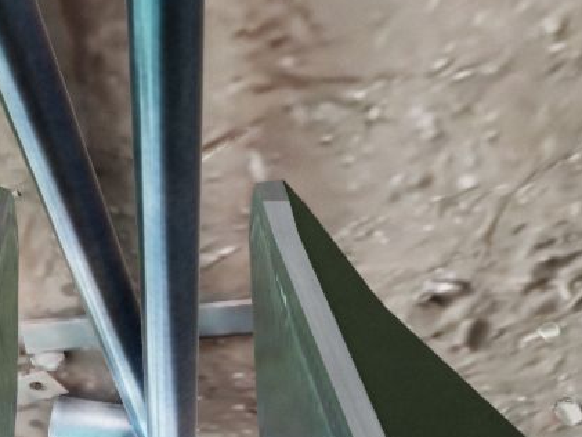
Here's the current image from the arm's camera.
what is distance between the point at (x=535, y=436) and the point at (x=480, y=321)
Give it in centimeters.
The distance is about 8.0 cm.

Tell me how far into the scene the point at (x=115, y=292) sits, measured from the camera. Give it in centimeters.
Looks like 21.0 cm.

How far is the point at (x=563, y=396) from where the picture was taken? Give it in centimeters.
Around 30.1 cm.

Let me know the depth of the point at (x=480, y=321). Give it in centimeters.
Maybe 26.9 cm.

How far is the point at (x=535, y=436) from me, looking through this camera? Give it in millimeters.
319 mm or so.

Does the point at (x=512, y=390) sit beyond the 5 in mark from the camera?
Yes.

